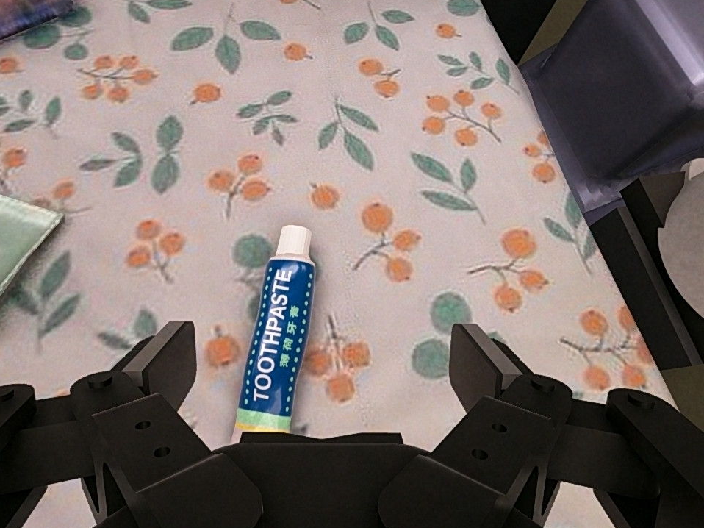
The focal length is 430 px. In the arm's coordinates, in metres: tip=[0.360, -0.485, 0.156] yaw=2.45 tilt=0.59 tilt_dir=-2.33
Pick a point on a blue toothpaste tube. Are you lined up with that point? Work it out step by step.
Blue toothpaste tube: pixel (263, 382)
Spot straight below the gripper: (311, 383)
Error right in the picture ~ -0.032 m
Error up in the picture ~ -0.002 m
Picture right, in the arm's axes = (cos(yaw), sin(yaw)) = (cos(2.45), sin(2.45)) = (-0.770, 0.638)
Picture up, in the arm's axes = (-sin(yaw), cos(yaw)) = (-0.638, -0.770)
Move = error right * picture right + error up * picture up = -0.032 * (-0.770, 0.638) + (-0.002) * (-0.638, -0.770) = (0.026, -0.019) m
Target = tip + move = (0.360, -0.485) + (0.026, -0.019) = (0.386, -0.504) m
Length of the move = sqrt(0.026**2 + (-0.019)**2) = 0.032 m
Lined up (within 0.02 m)? 0.032 >= 0.02, so no
